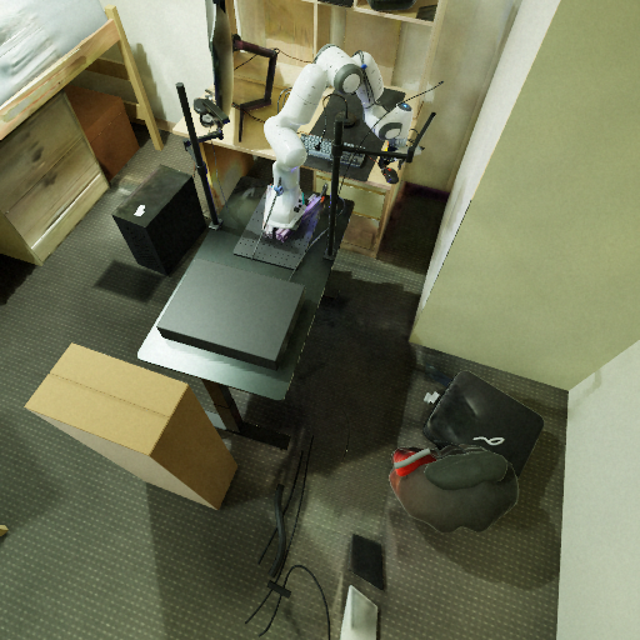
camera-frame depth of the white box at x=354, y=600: 1.85 meters
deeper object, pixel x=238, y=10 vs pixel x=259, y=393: pixel x=238, y=10
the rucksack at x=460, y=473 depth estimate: 1.76 meters
